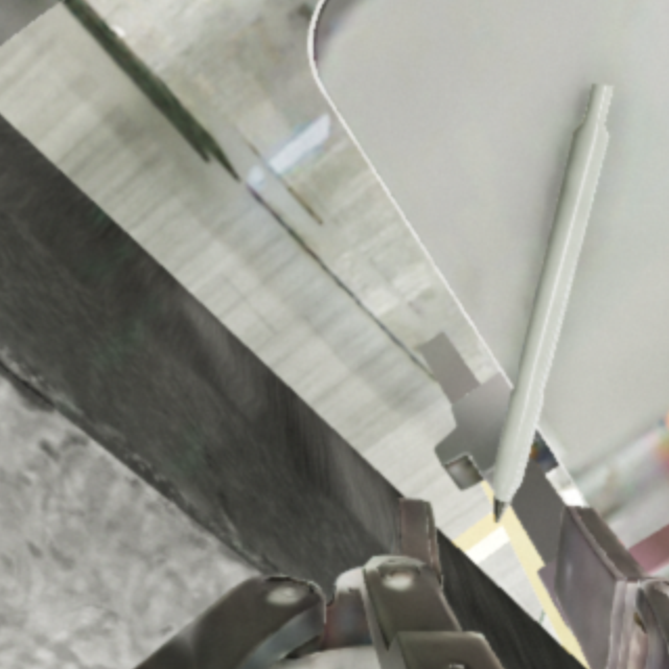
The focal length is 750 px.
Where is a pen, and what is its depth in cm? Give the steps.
Position in the image: (555, 281)
Endpoints: (495, 522), (602, 85)
Apparent size = sqrt((602 - 495)^2 + (522 - 85)^2) = 450 px
Actual size: about 14.3 cm
Distance = focal length * actual size / apparent size = 750 * 14.3 / 450 = 23.8 cm
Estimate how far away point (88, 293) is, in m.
0.241
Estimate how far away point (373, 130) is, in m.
0.213
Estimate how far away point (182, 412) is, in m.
0.239
